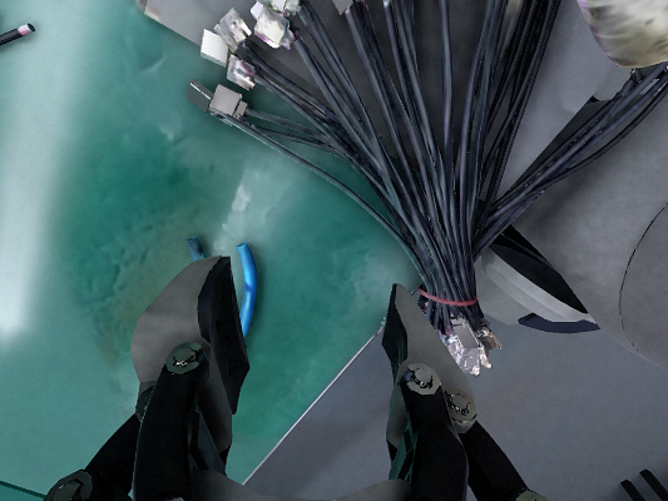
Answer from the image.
- I'd like the distance from the camera to the blue handled pliers near 250,284.
A) 12.2 centimetres
B) 24.8 centimetres
- B
- Pixel 490,413 or the black cable near 514,59: which one is nearer the camera?
A) the black cable near 514,59
B) pixel 490,413
- A
- Is distance camera to pixel 501,417 smaller than 190 centimetres?
A) No
B) Yes
- B
- Estimate the camera's range to pixel 550,307.
A) 37.0 centimetres
B) 20.9 centimetres
- A
- Quick one: pixel 242,60 or pixel 201,353, which is farther out from the camera?
A) pixel 201,353
B) pixel 242,60
- B
- Which is the more distant of pixel 610,368 and pixel 429,362?
A) pixel 429,362
B) pixel 610,368
- B
- Determine the distance from the blue handled pliers near 250,284 to the black cable near 514,59.
A) 39.1 centimetres
B) 22.5 centimetres
- B
- How far is pixel 242,60 from pixel 490,413?
A) 168.3 centimetres
B) 287.0 centimetres
- A
